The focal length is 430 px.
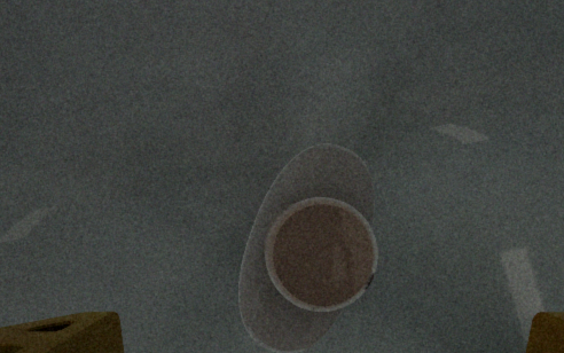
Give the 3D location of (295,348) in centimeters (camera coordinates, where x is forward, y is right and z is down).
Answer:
(14.0, 0.4, 5.6)

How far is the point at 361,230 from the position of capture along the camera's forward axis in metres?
0.109

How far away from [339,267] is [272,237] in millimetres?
18

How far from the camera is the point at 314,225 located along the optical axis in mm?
109

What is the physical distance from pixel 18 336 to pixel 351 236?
73 mm

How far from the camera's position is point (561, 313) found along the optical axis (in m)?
0.080

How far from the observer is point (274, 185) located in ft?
0.486

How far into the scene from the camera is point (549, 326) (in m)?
0.079

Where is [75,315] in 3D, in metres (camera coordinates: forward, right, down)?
(0.078, -0.037, 0.025)

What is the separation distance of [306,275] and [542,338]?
5.0cm

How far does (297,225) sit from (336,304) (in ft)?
0.071

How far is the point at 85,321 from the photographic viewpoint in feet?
0.244

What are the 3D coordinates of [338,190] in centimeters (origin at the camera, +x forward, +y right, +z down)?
(14.5, 1.9, 0.5)

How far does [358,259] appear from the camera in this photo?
0.357 feet

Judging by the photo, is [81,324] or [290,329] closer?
[81,324]

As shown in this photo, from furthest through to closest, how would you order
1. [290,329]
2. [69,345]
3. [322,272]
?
[290,329], [322,272], [69,345]

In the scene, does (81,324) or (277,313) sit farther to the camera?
(277,313)

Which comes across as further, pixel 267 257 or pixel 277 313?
pixel 277 313

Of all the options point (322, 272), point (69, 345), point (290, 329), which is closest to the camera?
point (69, 345)

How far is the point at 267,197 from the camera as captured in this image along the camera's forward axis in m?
0.148

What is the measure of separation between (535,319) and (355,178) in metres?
0.072

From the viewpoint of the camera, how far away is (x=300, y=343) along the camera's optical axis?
140 mm

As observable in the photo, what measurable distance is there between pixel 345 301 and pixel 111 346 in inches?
2.16
